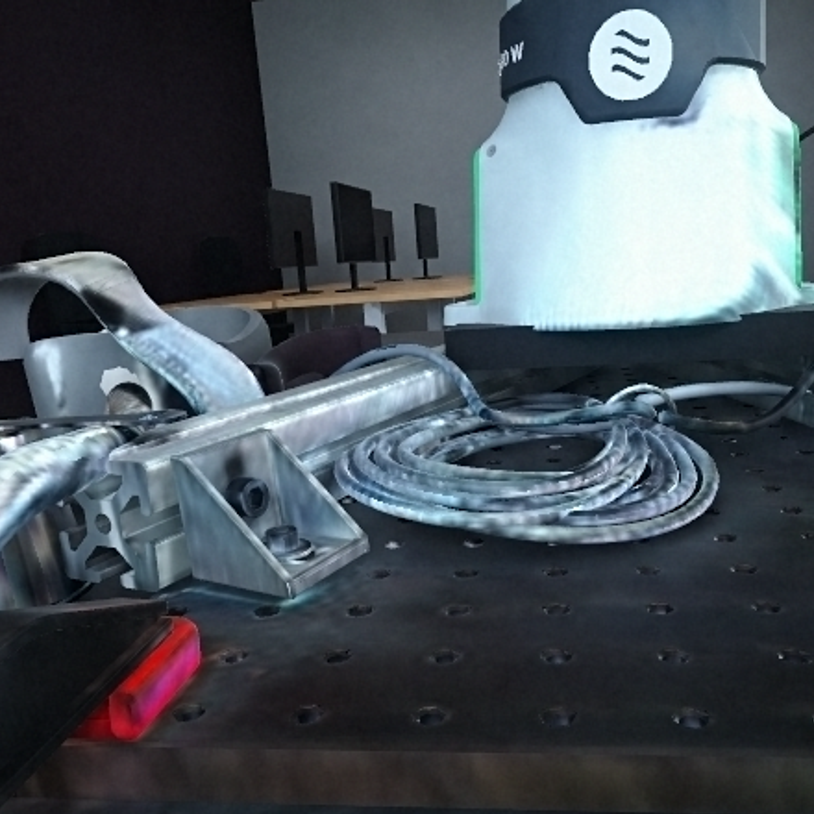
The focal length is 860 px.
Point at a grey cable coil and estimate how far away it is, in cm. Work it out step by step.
Pixel: (480, 491)
Edges: (335, 467), (717, 484)
Size in pixels = sqrt((717 - 335)^2 + (484 - 467)^2) = 382 px
True size ≈ 12.8 cm
Depth = focal length * true size / size in pixels = 860 * 12.8 / 382 = 28.8 cm
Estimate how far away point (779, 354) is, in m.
0.36
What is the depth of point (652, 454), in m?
0.33
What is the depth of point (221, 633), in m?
0.22
